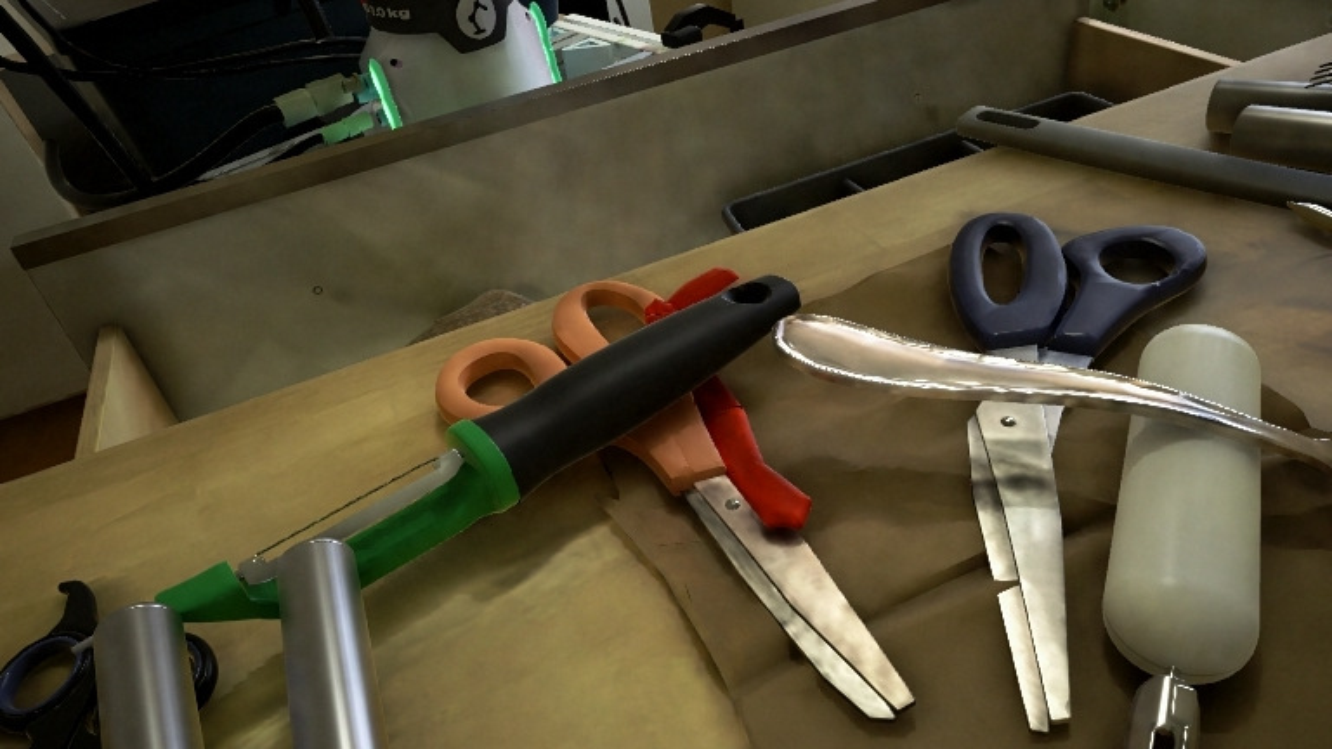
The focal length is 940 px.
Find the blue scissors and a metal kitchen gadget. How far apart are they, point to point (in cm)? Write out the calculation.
Blue scissors: pixel (1050, 271), depth ~ 30.4 cm
Metal kitchen gadget: pixel (328, 670), depth ~ 18.8 cm
Difference across the image ~ 21.3 cm
Depth difference = 30.4 - 18.8 = 11.6 cm
Total distance = sqrt(difference across the image**2 + depth difference**2) = sqrt(21.3**2 + 11.6**2) = 24.3 cm
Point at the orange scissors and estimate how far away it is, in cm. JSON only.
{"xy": [826, 640], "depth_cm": 21.0}
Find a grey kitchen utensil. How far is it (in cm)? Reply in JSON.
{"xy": [1062, 141], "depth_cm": 38.1}
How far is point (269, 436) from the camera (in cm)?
31.6
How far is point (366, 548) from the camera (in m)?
0.241
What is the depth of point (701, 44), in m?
0.674
